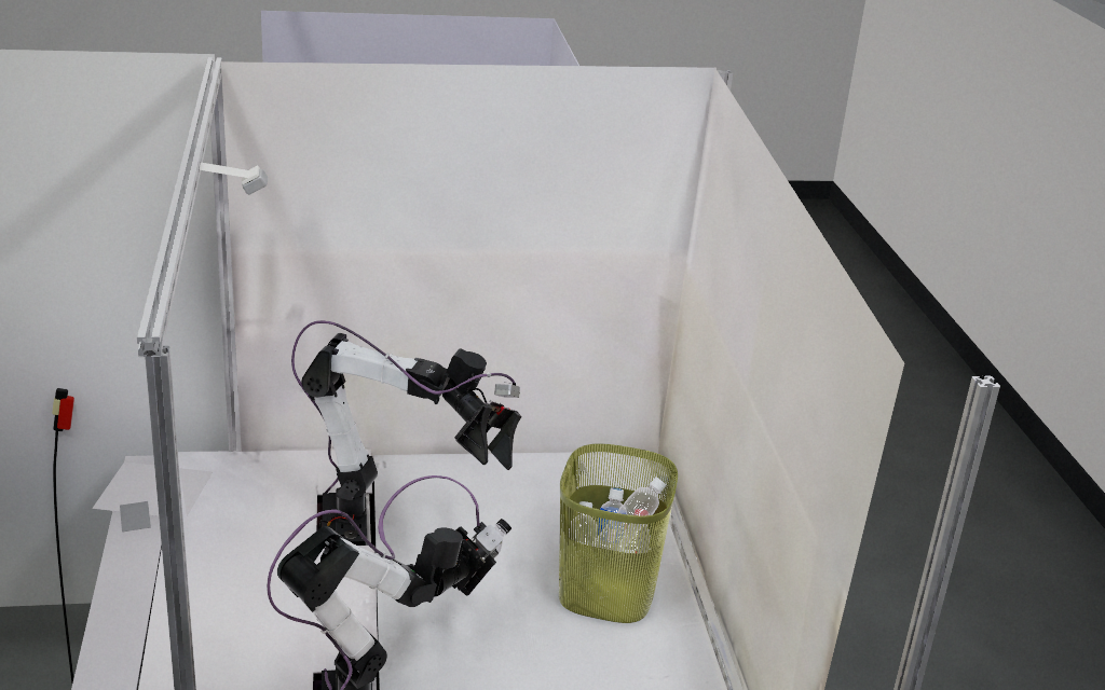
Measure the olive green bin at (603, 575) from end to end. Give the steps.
Real size ≈ 37.5 cm
Endpoints: (591, 617), (625, 446)
Apparent size = √((625 − 591)² + (617 − 446)²) = 174 px
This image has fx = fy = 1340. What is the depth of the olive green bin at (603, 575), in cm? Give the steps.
Depth = focal length × real size / apparent size = 1340 × 37.5 / 174 = 288.8 cm
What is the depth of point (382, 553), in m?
2.480
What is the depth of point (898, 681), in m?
2.163
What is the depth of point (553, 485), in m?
3.314
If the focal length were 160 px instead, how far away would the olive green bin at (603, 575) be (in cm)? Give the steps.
Depth = focal length × real size / apparent size = 160 × 37.5 / 174 = 34.5 cm
